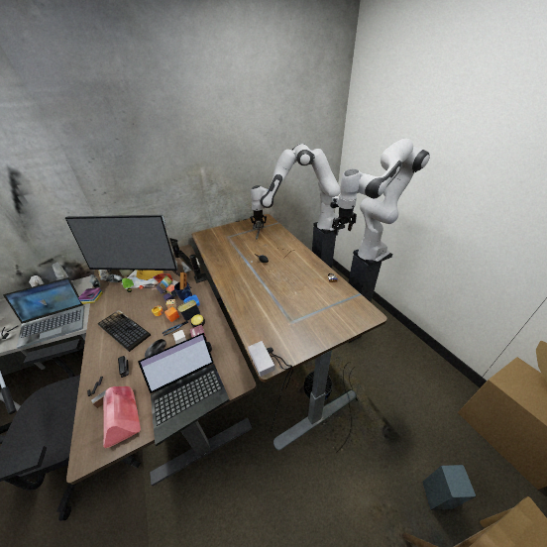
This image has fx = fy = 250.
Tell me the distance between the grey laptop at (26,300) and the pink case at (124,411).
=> 112 centimetres
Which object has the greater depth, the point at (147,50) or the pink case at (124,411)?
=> the point at (147,50)
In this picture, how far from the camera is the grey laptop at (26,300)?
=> 154 centimetres
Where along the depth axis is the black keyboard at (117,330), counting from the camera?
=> 142 centimetres
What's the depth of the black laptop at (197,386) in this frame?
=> 115 centimetres
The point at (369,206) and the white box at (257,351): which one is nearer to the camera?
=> the white box at (257,351)
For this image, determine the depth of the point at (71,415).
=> 138 centimetres
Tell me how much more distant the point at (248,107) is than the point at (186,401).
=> 68 centimetres
